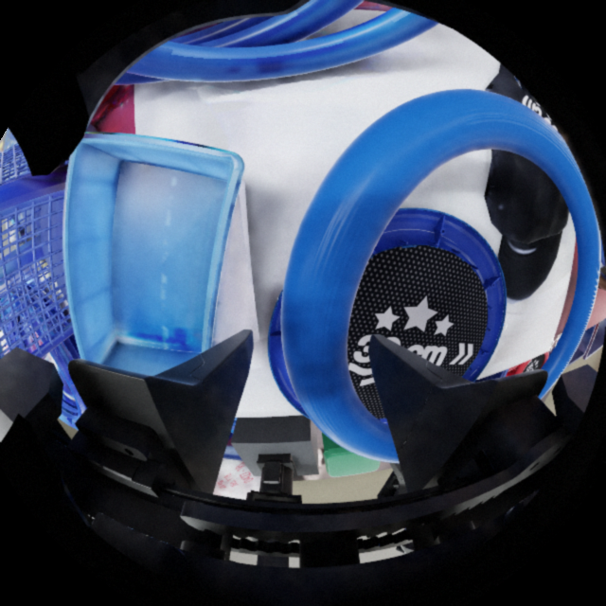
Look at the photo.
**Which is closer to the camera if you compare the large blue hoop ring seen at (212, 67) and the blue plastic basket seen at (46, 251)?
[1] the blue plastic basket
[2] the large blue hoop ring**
[2]

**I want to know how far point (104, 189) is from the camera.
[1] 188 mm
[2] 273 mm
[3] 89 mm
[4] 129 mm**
[4]

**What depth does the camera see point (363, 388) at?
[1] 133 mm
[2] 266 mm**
[2]

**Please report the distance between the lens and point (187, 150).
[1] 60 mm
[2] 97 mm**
[2]

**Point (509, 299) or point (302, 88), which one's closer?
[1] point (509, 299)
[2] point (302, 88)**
[2]

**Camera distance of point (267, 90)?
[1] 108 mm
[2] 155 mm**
[2]

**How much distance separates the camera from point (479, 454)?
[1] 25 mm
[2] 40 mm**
[2]

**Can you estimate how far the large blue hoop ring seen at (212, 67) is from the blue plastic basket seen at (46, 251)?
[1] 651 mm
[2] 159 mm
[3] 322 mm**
[3]

